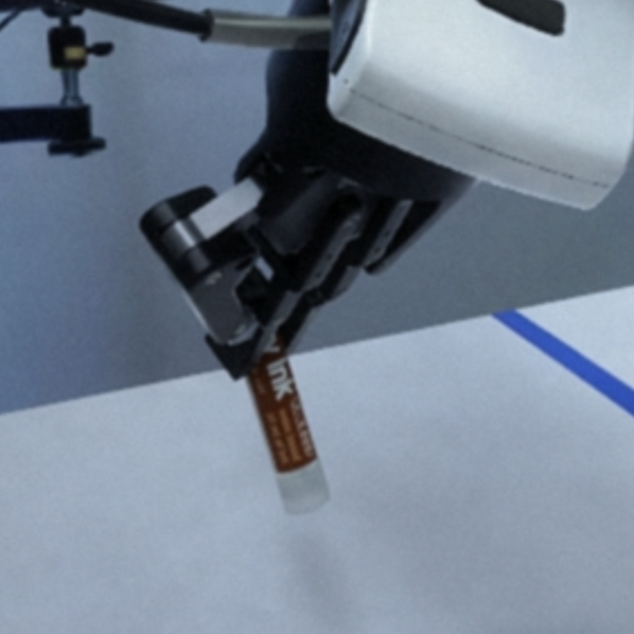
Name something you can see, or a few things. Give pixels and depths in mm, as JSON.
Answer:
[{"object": "orange brown marker", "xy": [276, 429], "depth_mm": 393}]

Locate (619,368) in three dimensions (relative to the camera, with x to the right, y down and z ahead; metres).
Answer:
(0.218, 0.038, 0.722)

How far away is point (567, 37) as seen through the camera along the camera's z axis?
206 mm

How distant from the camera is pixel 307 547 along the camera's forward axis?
55.7 cm

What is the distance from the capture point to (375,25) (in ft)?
0.629

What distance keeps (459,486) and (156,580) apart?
0.171 meters

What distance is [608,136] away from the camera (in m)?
0.201

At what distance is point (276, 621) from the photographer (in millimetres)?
506

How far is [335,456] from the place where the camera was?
2.097 ft

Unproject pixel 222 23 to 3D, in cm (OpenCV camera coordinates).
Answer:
(-2.1, -6.4, 22.3)

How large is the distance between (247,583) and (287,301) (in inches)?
9.17

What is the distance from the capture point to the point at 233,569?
545mm

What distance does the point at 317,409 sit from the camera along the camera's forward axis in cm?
69.7
